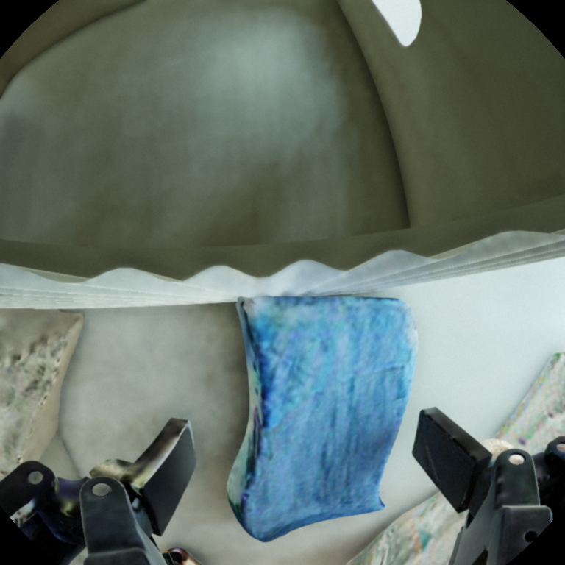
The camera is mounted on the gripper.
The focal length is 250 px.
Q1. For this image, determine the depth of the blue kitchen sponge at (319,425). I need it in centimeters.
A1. 7.6 cm.

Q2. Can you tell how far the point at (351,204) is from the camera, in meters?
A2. 0.096 m.

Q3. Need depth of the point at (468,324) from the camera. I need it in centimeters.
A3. 9.8 cm.

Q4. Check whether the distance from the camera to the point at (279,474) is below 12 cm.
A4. Yes.

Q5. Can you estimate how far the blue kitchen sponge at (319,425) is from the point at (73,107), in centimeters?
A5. 22.3 cm.

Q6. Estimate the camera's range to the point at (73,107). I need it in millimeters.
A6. 92 mm.

